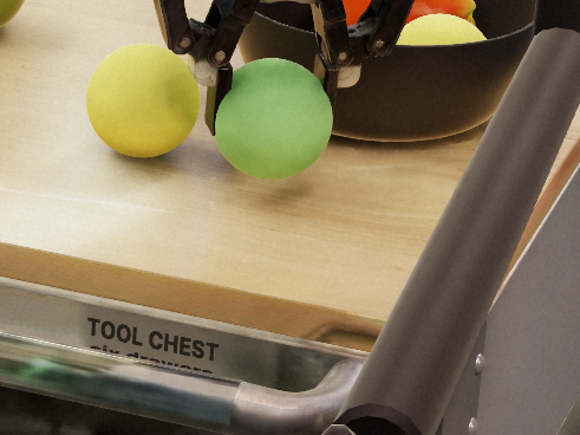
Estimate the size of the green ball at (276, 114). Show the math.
True size ~ 6.0 cm
Edge pixels: (252, 175), (298, 63)
Size in the image = sqrt((298 - 252)**2 + (175 - 63)**2) = 121 px
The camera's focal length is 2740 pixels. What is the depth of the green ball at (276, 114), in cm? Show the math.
Depth = focal length * true size / size in the image = 2740 * 6.0 / 121 = 135.9 cm
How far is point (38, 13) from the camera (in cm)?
162.1
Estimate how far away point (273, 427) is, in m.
1.21
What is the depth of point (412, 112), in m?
1.43
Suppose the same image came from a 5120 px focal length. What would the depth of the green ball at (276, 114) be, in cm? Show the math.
Depth = focal length * true size / size in the image = 5120 * 6.0 / 121 = 253.9 cm
